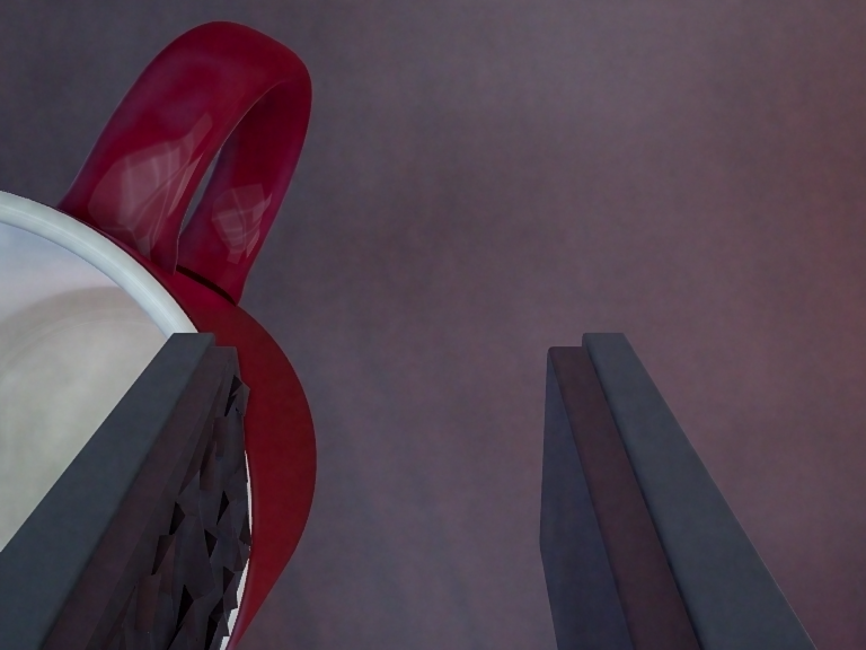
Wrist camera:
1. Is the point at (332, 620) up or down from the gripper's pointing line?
down
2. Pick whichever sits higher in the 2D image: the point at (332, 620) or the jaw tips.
the jaw tips
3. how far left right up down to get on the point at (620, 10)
right: 5.9 centimetres, up: 2.2 centimetres
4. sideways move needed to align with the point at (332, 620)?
left: 3.1 centimetres
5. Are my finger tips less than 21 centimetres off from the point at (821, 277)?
no
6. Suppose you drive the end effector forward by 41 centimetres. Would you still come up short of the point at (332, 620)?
no
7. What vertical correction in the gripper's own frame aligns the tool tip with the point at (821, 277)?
down: 5.8 centimetres
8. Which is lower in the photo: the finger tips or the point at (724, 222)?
the finger tips
